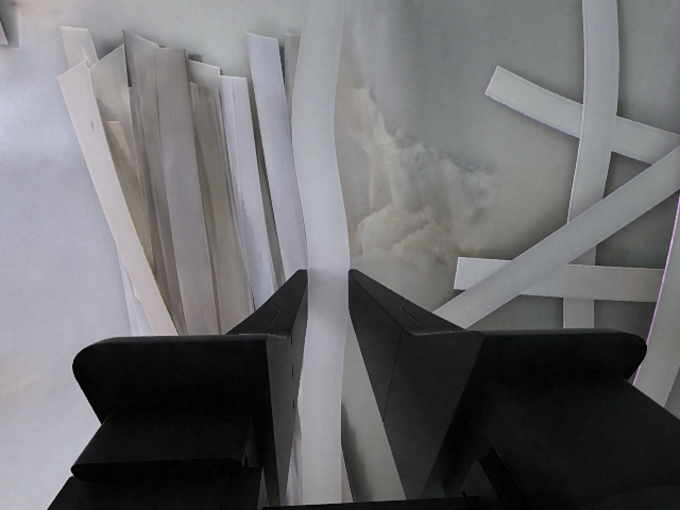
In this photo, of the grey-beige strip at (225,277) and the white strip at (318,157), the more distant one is the grey-beige strip.
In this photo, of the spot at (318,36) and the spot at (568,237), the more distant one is the spot at (568,237).
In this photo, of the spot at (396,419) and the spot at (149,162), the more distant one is the spot at (149,162).
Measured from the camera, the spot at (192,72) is 13.7 centimeters away.
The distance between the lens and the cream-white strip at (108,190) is 12.1 centimeters.
